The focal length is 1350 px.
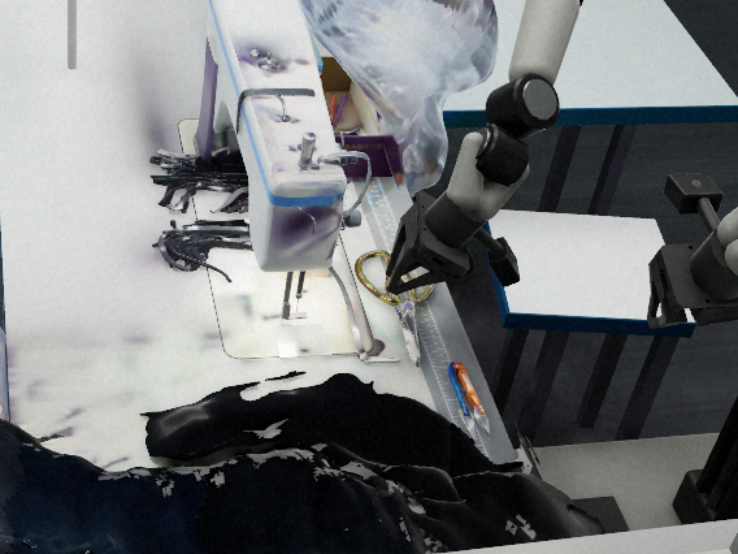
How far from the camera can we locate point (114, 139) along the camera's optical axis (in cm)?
180.5

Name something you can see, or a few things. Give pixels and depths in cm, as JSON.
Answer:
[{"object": "yellow handled scissors", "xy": [411, 340], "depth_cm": 158.0}, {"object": "black garment", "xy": [377, 435], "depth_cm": 145.1}, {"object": "white sewing machine", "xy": [278, 281], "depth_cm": 163.4}]

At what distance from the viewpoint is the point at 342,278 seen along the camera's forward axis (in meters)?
1.66

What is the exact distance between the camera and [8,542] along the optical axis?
1117 mm

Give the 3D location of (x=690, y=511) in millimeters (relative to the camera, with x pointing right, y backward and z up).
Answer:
(504, -2140, -368)

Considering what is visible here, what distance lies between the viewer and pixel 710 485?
2.10 metres

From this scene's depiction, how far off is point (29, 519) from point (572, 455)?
1.27 m

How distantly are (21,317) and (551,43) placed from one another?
2.200ft

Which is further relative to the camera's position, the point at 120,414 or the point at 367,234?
the point at 367,234

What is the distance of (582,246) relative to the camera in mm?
2270

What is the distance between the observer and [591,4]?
2.44 metres

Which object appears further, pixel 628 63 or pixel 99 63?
pixel 628 63

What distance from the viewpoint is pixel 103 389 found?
1.46 m

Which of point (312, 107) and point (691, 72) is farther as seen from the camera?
point (691, 72)

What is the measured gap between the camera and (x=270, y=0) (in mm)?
1707

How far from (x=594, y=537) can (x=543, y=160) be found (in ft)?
7.41

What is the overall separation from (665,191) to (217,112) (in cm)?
62.8

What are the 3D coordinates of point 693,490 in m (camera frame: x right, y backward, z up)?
(0.505, -2.129, -0.334)
